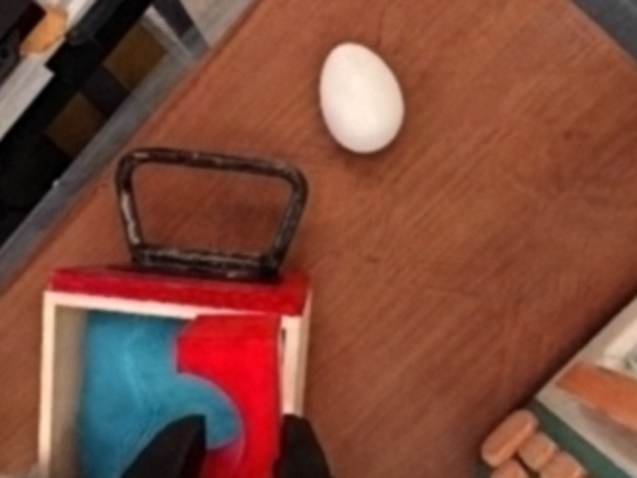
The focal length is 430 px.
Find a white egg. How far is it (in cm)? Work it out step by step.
Position in the image: (346, 107)
Endpoints: (362, 47), (362, 151)
Span in pixels = 151 - 47 = 104 px
True span ≈ 5.2 cm
Distance = focal length · true span / span in pixels = 430 · 5.2 / 104 = 21.5 cm
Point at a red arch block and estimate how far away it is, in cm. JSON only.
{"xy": [232, 362], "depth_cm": 12.1}
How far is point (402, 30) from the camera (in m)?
0.251
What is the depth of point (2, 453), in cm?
28.5
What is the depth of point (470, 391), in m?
0.262
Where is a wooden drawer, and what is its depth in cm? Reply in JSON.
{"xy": [152, 286], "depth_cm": 18.4}
